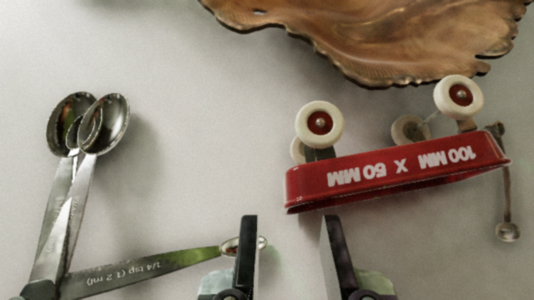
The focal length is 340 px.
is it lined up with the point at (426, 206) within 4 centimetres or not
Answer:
no
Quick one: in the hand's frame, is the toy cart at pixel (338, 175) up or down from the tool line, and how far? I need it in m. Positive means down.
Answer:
-0.025
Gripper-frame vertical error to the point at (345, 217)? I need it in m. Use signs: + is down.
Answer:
0.019
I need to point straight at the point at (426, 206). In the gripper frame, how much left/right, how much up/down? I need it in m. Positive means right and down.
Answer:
(0.076, 0.014)
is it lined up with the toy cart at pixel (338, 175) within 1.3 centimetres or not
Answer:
no
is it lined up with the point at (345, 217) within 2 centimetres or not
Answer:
no
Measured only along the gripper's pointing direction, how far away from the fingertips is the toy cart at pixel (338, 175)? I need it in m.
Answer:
0.006
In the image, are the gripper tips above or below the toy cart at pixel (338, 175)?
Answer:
below
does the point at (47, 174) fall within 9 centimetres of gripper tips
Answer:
no
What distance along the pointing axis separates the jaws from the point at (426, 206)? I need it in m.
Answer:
0.032
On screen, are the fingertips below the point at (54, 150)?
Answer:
yes
